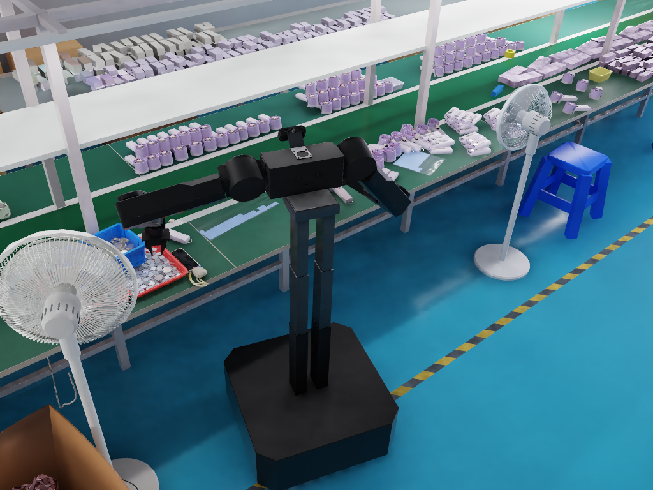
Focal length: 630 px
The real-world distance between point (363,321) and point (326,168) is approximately 1.38 m.
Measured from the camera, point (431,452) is 2.67 m away.
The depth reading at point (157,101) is 2.58 m.
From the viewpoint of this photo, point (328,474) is 2.53 m away.
